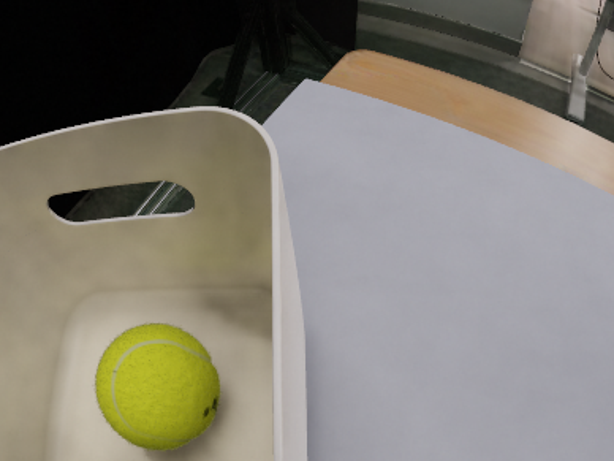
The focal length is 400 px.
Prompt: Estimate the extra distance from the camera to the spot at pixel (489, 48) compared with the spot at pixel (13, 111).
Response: around 651 mm

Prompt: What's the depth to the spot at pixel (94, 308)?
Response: around 252 mm

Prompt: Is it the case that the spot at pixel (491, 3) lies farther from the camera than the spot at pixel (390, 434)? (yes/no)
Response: yes

